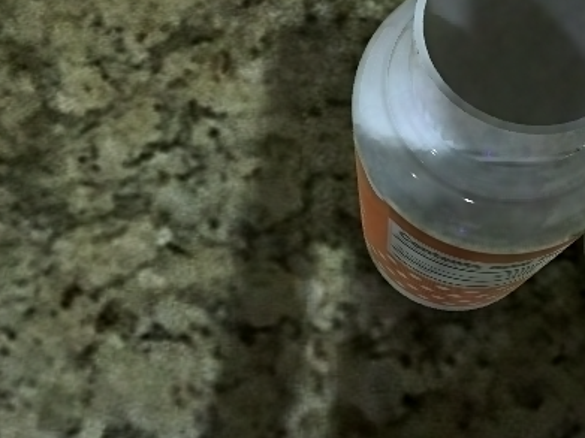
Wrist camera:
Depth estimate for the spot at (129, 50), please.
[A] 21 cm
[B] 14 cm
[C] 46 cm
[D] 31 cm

A

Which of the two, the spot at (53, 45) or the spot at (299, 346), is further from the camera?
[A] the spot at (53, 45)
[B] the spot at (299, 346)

A

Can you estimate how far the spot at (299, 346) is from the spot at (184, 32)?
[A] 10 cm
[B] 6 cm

A

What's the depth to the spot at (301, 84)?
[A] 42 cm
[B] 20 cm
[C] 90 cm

B

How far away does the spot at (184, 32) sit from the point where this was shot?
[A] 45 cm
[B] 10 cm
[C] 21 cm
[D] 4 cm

C

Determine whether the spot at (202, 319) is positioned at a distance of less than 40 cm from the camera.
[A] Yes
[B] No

A

